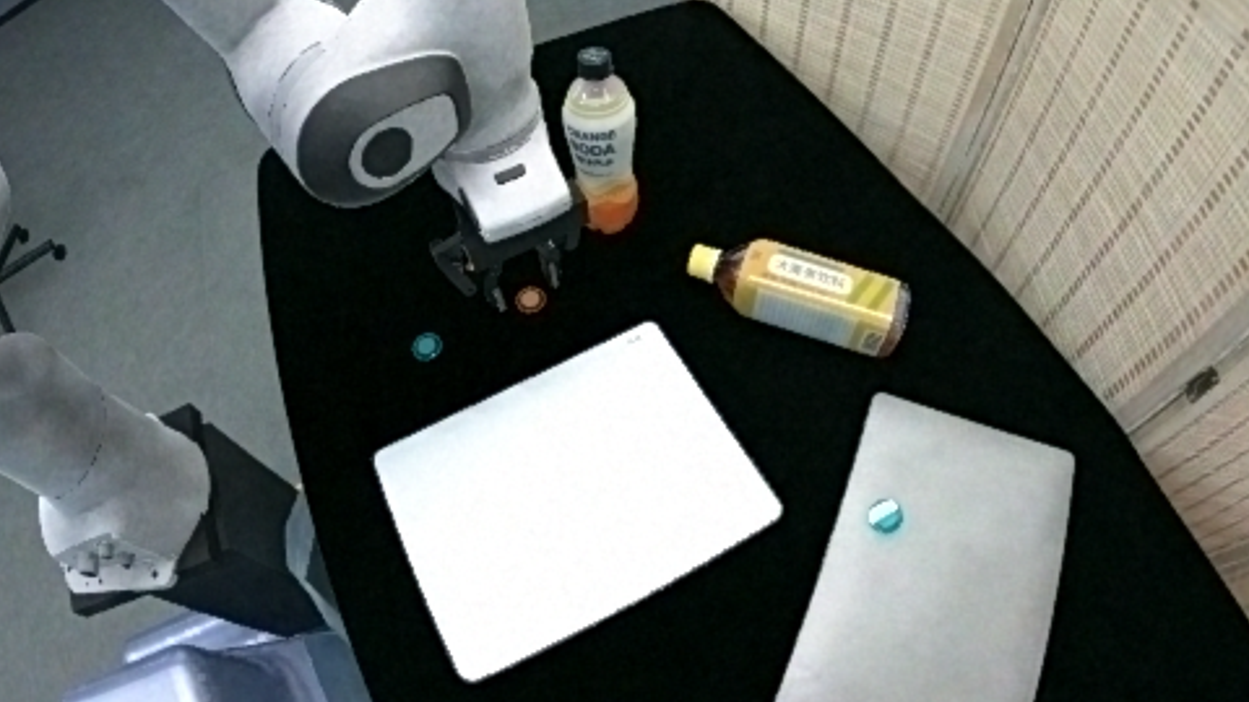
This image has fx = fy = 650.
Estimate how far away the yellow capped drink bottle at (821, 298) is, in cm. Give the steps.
Physical span ≈ 18.5 cm
Edge pixels: (713, 264), (905, 324)
Span in pixels = √((905 − 713)² + (324 − 264)²) = 201 px
Distance = focal length × physical span ÷ span in pixels = 650 × 18.5 ÷ 201 = 59.8 cm
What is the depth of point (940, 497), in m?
0.51
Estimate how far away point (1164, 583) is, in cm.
47.3
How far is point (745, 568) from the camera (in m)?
0.49
